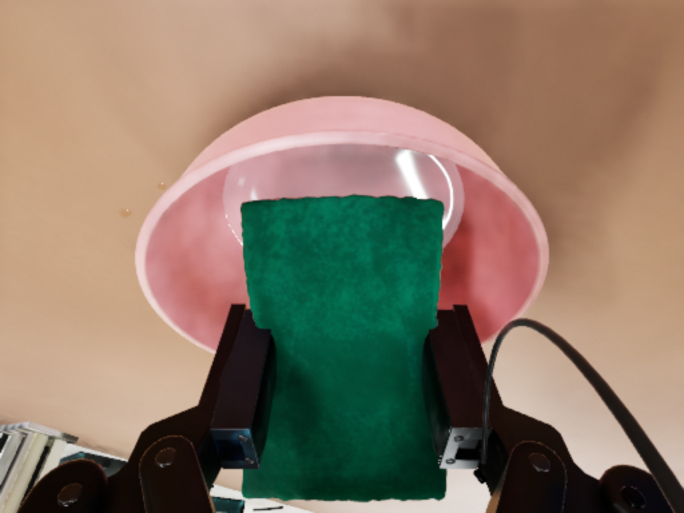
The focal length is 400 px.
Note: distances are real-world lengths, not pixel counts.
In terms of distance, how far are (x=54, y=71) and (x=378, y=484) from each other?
0.578 ft

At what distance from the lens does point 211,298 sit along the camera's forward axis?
6.73 inches

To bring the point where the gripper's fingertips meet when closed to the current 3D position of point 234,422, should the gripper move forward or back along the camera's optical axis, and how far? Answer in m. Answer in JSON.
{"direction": "back", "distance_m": 0.048}

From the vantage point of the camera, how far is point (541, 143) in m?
0.155

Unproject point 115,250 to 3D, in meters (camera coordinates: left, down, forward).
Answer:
(0.117, -0.003, 0.207)

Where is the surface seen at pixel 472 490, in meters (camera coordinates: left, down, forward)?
(-0.223, 0.402, 0.685)

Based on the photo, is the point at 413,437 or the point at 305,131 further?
the point at 413,437

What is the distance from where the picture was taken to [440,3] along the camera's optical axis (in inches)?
4.66

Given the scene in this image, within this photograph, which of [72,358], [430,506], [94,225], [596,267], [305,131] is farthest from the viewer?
[430,506]

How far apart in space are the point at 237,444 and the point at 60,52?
5.35 inches

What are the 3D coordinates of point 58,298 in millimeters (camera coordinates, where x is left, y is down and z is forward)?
(172, 26, 242)

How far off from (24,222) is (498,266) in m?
0.217

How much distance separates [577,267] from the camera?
21.3cm

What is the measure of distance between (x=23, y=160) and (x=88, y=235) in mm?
45

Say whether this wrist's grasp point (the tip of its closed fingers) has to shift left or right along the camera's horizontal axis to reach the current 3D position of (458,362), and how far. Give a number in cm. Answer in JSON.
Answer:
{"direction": "right", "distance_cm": 3.3}

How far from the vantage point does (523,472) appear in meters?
0.089

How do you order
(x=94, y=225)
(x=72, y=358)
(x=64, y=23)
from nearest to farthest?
1. (x=64, y=23)
2. (x=94, y=225)
3. (x=72, y=358)

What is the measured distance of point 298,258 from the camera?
13.1 centimetres

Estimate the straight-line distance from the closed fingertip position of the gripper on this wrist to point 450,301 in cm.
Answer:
5.6

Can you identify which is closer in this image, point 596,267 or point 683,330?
point 596,267

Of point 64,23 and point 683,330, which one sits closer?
point 64,23

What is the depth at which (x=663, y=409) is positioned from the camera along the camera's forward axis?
37.4cm

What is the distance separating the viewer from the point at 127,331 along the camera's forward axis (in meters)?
0.273

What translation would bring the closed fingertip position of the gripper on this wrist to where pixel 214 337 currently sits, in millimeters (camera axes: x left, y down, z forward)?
(56, 12, 18)

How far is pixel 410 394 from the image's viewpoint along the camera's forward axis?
132mm

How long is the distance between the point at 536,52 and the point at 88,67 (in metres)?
0.148

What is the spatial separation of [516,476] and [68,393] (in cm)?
40.2
